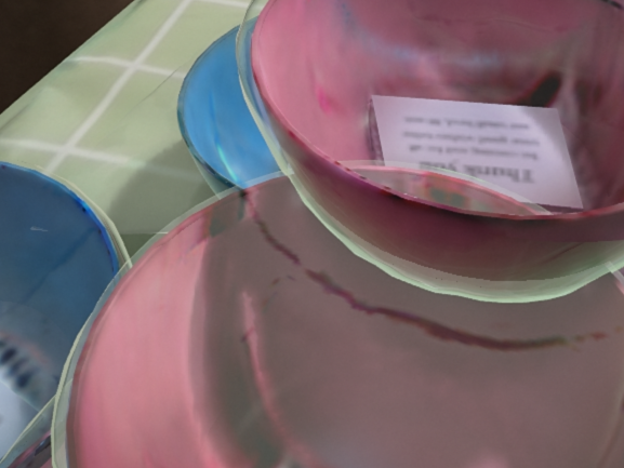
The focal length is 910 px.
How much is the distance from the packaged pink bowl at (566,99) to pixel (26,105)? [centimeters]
18.1 cm
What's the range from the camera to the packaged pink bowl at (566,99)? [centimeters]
14.2 cm
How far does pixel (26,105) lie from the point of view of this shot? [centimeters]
27.1 cm
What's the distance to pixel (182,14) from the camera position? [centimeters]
30.0 cm
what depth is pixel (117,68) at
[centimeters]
28.0 cm
